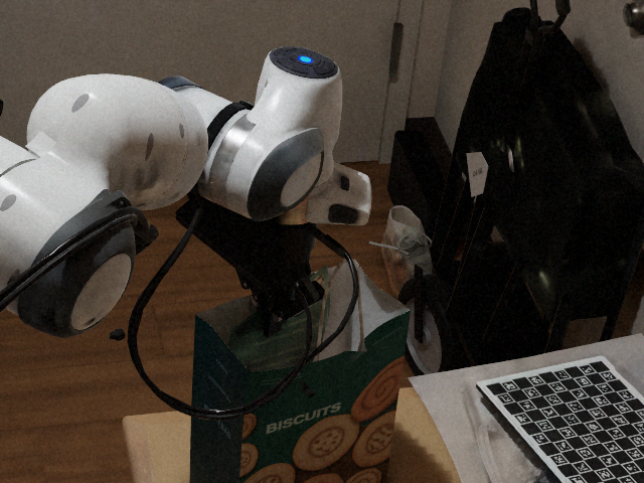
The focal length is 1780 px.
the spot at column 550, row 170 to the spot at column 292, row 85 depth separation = 1.09 meters
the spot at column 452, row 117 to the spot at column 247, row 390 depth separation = 1.90 meters
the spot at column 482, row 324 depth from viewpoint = 3.21 meters
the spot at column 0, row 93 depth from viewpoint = 3.59 meters
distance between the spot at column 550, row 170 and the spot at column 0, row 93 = 1.31 meters
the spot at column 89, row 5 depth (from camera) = 3.51 meters
